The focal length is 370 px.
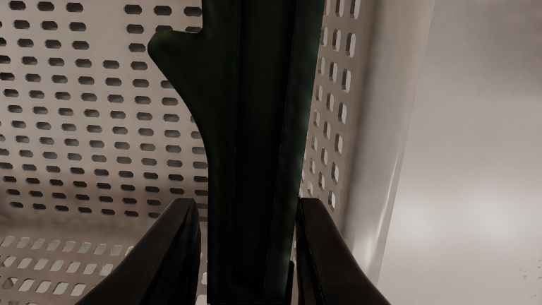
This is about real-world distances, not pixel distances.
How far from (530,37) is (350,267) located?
0.181 meters

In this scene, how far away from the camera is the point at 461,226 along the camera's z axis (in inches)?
8.93

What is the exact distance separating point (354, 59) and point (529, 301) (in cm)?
24.1

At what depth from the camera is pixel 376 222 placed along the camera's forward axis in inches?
4.26

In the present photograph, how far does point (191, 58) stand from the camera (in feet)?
0.251

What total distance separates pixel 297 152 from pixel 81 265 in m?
0.196

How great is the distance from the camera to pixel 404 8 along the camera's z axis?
8.5cm

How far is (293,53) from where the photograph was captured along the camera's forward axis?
0.242 feet

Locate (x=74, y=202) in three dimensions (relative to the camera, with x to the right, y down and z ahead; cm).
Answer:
(-12.7, 3.2, 23.5)

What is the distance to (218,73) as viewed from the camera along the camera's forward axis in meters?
0.077

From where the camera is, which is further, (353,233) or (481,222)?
(481,222)

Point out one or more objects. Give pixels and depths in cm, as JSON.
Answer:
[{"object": "white plastic basket", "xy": [102, 44], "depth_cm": 19.5}]

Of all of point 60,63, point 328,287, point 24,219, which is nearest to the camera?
point 328,287

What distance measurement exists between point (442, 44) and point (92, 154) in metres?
0.207

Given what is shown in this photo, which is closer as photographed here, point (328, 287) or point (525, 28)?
point (328, 287)

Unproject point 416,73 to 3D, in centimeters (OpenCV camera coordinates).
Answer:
(3.6, -1.9, 9.0)

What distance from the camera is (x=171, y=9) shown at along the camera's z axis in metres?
0.193

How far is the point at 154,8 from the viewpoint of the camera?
19.4 centimetres
